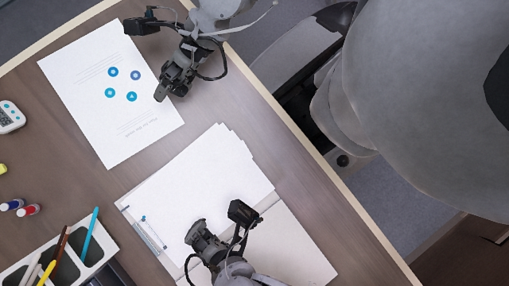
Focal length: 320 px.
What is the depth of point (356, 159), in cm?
121.8
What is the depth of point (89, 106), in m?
0.752
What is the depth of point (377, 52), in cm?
28.3
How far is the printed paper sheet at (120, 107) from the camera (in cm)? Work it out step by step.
True size ~ 29.7 cm
Edge pixels: (77, 39), (145, 146)
Size in the image = sqrt((145 - 77)**2 + (146 - 39)**2) = 127 px
Distance = focal length * true size / size in the image = 320 * 29.7 / 127 = 74.8 cm
